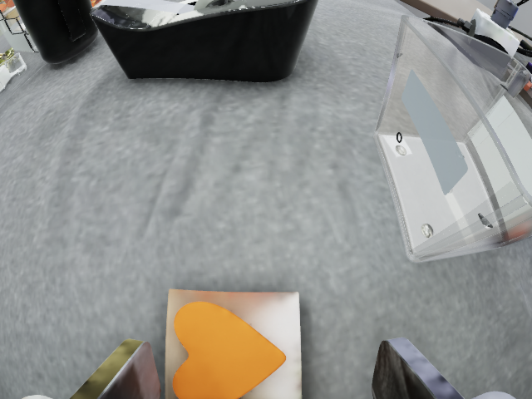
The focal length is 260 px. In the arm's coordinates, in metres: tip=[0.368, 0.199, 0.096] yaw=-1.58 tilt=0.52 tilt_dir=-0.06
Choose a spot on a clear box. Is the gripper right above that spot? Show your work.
Clear box: at (442, 194)
Going straight down, the gripper lands at: (265, 362)
Error right in the image ≈ 0.064 m
Error up in the image ≈ 0.051 m
Image right, in the arm's axes = (cos(yaw), sin(yaw)) = (cos(-1.58), sin(-1.58)) = (-0.009, -1.000)
Image up, in the arm's axes = (-sin(yaw), cos(yaw)) = (1.000, -0.009)
Move = error right × image right + error up × image up = 0.064 × (-0.009, -1.000) + 0.051 × (1.000, -0.009) = (0.050, -0.064) m
New position = tip + move = (0.368, 0.199) + (0.050, -0.064) = (0.418, 0.135) m
Distance to move = √(0.050² + (-0.064)²) = 0.081 m
Lined up (within 0.02 m)? 0.081 ≥ 0.02, so no
